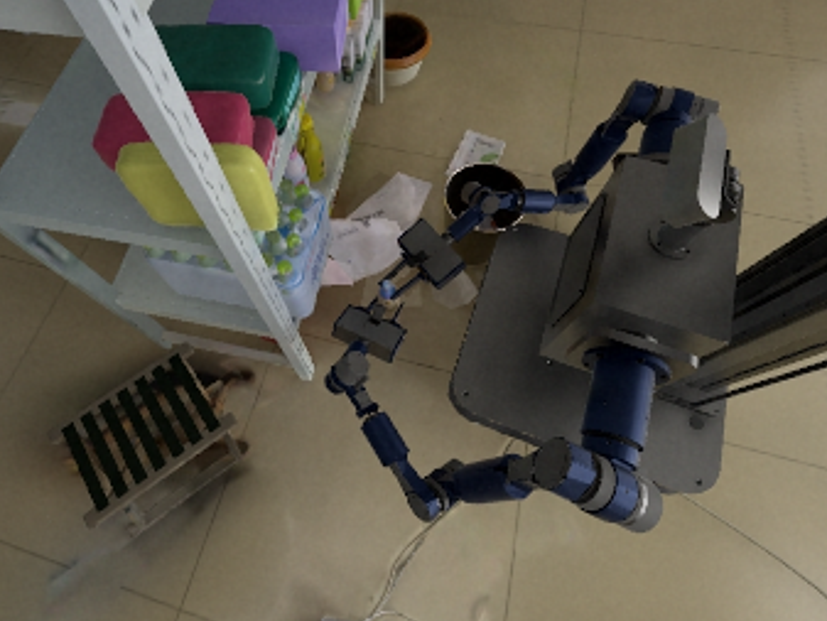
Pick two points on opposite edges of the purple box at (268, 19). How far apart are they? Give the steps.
Real size ≈ 25.0 cm
Edges: (209, 19), (347, 19)
Size in the image = 347 − 209 = 138 px
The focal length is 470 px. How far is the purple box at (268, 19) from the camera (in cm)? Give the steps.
Distance = focal length × real size ÷ size in the image = 470 × 25.0 ÷ 138 = 85.1 cm
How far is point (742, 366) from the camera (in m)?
0.862
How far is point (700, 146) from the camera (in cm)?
57.2
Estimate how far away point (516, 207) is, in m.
1.151
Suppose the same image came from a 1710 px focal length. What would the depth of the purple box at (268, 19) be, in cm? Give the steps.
Distance = focal length × real size ÷ size in the image = 1710 × 25.0 ÷ 138 = 309.8 cm
